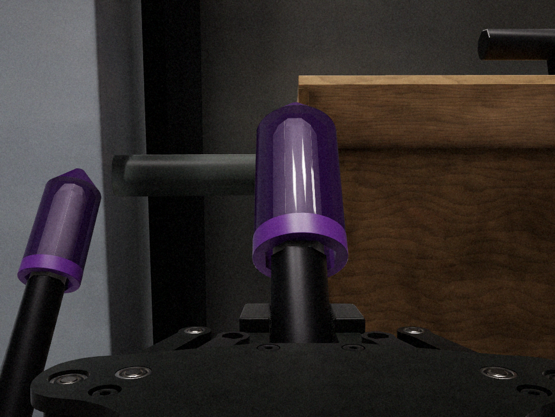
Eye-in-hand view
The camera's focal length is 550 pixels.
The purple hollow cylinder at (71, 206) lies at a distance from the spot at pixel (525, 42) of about 24.0 centimeters.
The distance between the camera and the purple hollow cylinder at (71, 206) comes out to 27.3 centimeters.
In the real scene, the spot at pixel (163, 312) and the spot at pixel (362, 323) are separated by 68.1 centimeters, point to point.
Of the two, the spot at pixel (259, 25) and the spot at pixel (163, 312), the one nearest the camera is the spot at pixel (259, 25).
